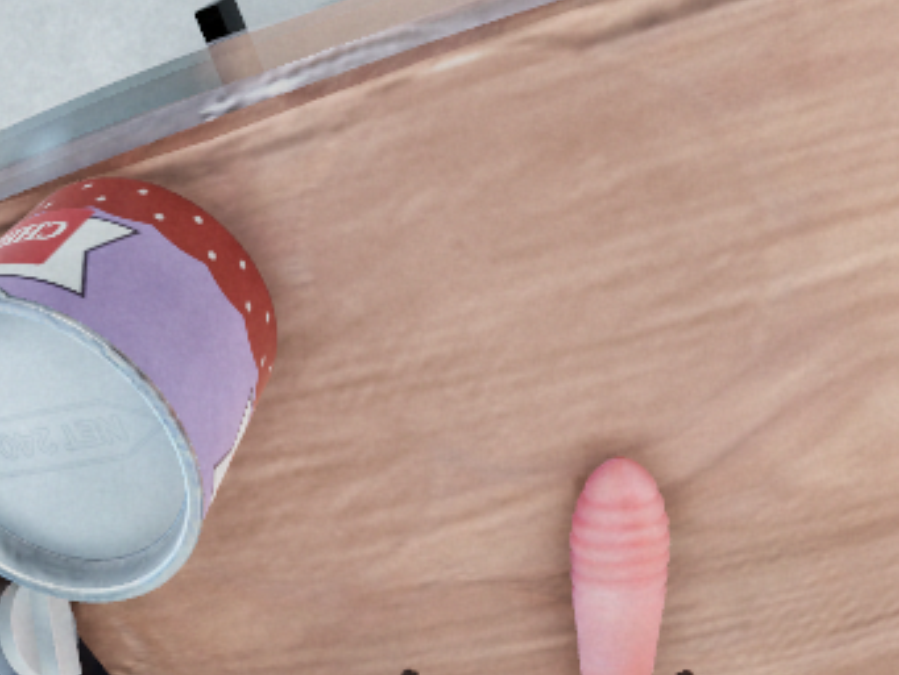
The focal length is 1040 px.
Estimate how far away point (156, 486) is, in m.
0.174
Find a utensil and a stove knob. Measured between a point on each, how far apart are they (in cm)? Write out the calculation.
Utensil: at (615, 652), depth ≈ 23.5 cm
Stove knob: at (43, 620), depth ≈ 23.1 cm
Difference in the image plane ≈ 14.5 cm
Depth difference = 23.5 − 23.1 = 0.4 cm
Total distance = √(difference in the image plane² + depth difference²) = √(14.5² + 0.4²) = 14.5 cm
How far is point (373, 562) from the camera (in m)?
0.244
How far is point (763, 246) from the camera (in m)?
0.208
